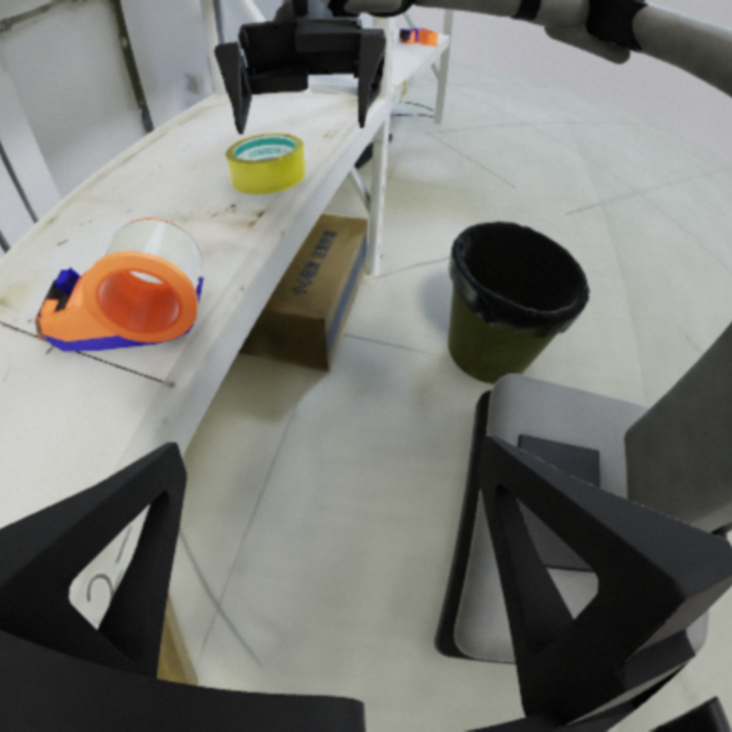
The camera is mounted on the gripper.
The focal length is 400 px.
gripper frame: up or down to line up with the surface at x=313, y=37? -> up
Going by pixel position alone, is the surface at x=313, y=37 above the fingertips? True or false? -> true
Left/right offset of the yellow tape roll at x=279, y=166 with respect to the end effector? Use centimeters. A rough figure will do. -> left by 6 centimeters
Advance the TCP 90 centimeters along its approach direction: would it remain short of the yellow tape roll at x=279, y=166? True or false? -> false
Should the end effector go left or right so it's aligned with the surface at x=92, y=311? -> left
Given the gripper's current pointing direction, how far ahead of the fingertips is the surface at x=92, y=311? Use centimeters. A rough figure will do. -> roughly 17 centimeters
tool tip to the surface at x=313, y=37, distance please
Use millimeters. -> roughly 311 millimeters
